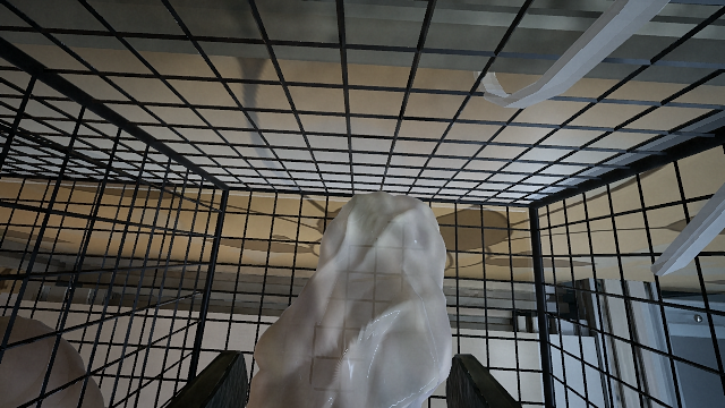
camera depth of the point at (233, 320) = 115 mm
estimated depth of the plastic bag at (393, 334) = 80 mm
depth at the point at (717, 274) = 359 mm
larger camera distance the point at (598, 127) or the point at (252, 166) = the point at (252, 166)
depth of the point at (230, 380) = 81 mm
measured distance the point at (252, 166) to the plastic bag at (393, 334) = 60 mm
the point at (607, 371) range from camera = 84 mm
